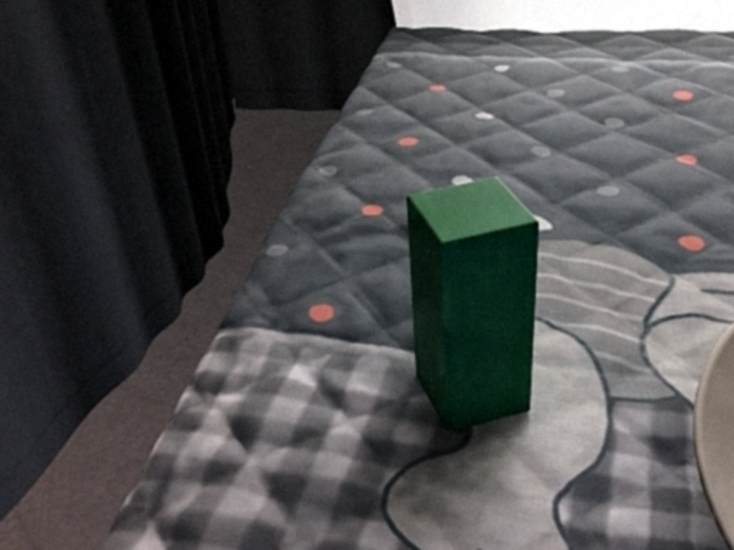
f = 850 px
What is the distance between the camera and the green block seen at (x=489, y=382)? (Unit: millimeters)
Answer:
248 millimetres
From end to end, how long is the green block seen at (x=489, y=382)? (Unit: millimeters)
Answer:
72 millimetres
